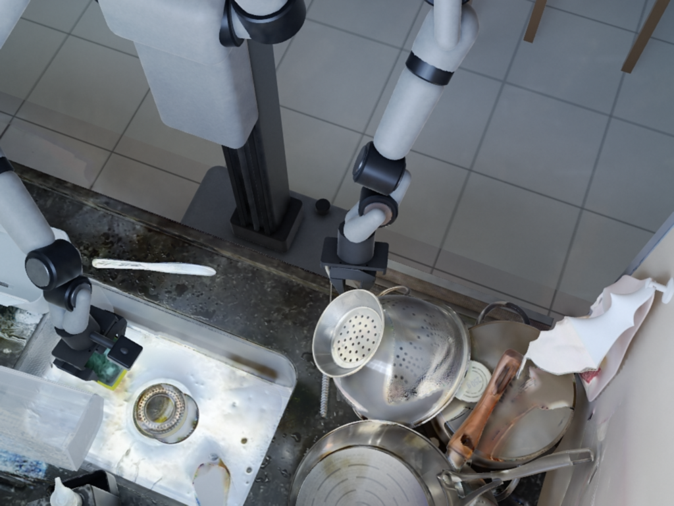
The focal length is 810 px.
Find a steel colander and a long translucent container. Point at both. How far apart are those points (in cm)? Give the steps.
Steel colander: at (385, 339), depth ≈ 114.3 cm
Long translucent container: at (40, 416), depth ≈ 128.7 cm
Gap in the image plane ≈ 55.7 cm
Depth gap = 128.7 - 114.3 = 14.4 cm
Total distance = sqrt(gap in the image plane^2 + depth gap^2) = sqrt(55.7^2 + 14.4^2) = 57.5 cm
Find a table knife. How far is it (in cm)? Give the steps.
Pixel: (133, 264)
Opposite edges: (92, 261), (215, 270)
Apparent size = sqrt((215 - 92)^2 + (270 - 261)^2) = 123 px
True size ≈ 21.5 cm
Distance = focal length * true size / apparent size = 810 * 21.5 / 123 = 141.6 cm
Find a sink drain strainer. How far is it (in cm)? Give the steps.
Pixel: (152, 418)
Opposite edges: (141, 428), (178, 390)
Apparent size = sqrt((178 - 141)^2 + (428 - 390)^2) = 53 px
True size ≈ 8.9 cm
Distance = focal length * true size / apparent size = 810 * 8.9 / 53 = 136.0 cm
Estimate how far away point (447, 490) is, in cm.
110.5
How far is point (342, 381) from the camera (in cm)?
117.8
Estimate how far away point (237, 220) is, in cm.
209.6
